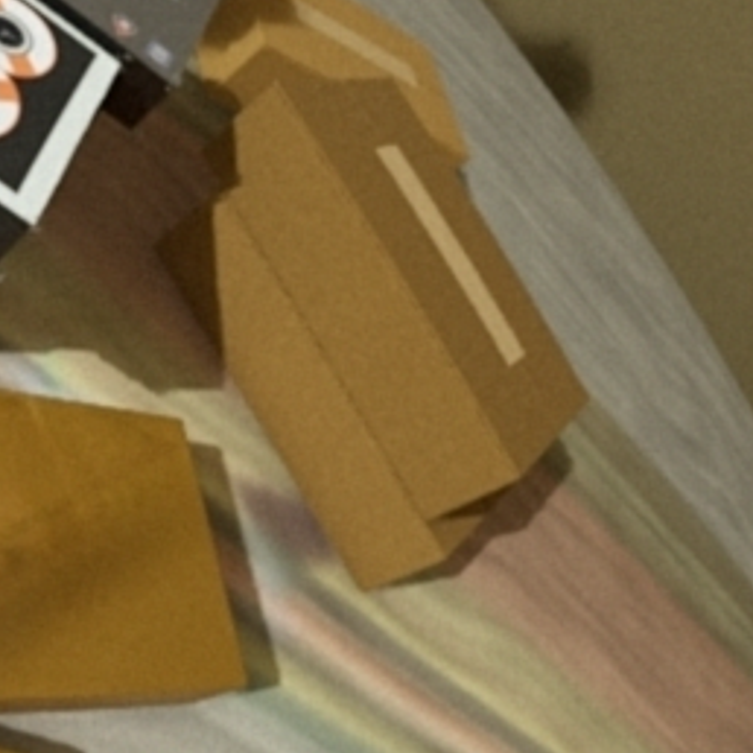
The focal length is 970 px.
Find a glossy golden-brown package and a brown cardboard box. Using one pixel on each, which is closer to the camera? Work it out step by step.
Glossy golden-brown package: pixel (51, 561), depth ≈ 32.3 cm
Brown cardboard box: pixel (483, 407), depth ≈ 40.8 cm
Comparison: 32.3 < 40.8
Closer to the camera: glossy golden-brown package
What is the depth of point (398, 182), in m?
0.439
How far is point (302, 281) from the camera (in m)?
0.432
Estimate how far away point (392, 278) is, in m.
0.406
